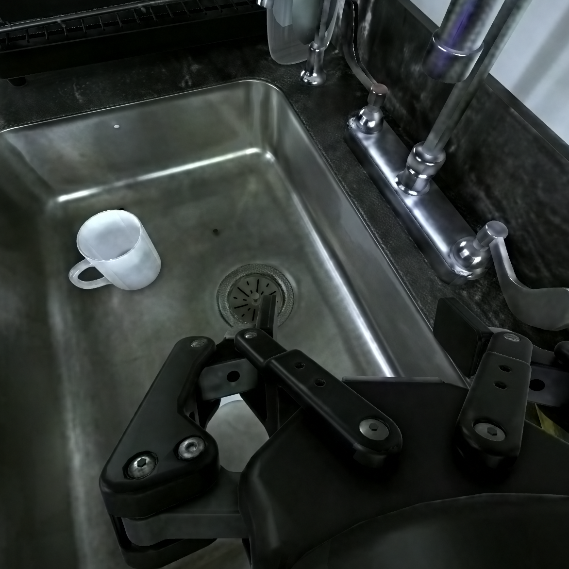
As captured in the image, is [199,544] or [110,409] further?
[110,409]

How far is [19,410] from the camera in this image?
0.298 m

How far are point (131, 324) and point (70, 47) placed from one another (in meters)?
0.360

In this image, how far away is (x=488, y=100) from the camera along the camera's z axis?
305mm

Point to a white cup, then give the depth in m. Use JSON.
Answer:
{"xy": [109, 249], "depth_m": 0.450}

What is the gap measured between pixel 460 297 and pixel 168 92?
45.0cm

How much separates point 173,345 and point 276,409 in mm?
359

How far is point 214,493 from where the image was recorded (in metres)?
0.069

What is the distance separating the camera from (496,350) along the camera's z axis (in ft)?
0.340

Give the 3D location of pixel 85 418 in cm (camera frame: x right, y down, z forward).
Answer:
(-23.5, 15.9, 36.9)

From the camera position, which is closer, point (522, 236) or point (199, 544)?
point (199, 544)

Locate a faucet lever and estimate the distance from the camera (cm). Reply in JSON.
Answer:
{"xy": [535, 313], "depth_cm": 22.3}

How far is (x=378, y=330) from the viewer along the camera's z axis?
15.81 inches

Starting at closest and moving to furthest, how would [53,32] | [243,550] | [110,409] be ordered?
[243,550] < [110,409] < [53,32]

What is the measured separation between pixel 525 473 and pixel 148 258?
0.428 metres

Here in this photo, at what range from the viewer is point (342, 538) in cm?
4.0

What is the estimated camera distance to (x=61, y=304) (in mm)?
427

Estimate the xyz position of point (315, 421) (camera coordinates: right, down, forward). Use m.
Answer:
(0.008, 0.035, 0.080)

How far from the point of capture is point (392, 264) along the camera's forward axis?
329 millimetres
